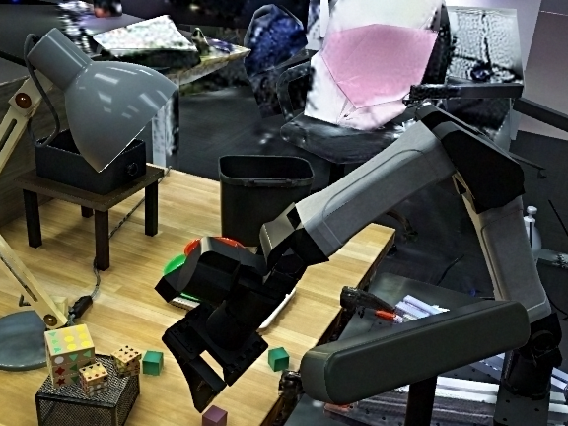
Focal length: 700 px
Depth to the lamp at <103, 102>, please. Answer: ~33.6 inches
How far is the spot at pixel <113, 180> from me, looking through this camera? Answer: ~51.2 inches
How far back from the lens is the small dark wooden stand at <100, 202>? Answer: ~49.8 inches
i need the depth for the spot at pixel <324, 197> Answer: ~31.9 inches
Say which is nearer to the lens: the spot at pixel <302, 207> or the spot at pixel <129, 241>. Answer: the spot at pixel <302, 207>
